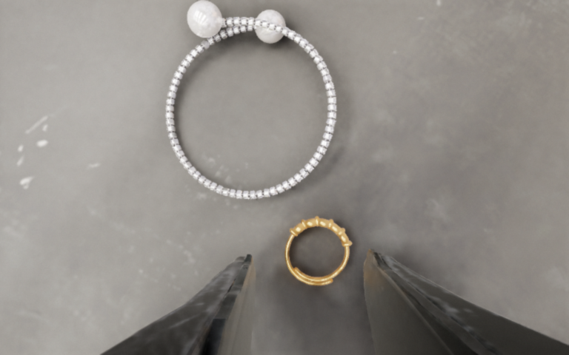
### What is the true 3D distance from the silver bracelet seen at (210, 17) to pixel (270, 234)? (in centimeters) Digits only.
7.0

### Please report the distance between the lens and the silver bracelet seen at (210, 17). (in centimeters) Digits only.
11.0

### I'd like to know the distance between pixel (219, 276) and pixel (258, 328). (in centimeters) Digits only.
4.5

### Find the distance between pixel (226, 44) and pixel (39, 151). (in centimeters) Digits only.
7.3

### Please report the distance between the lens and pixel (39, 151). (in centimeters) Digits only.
12.4

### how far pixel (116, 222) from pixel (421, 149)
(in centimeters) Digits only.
10.5

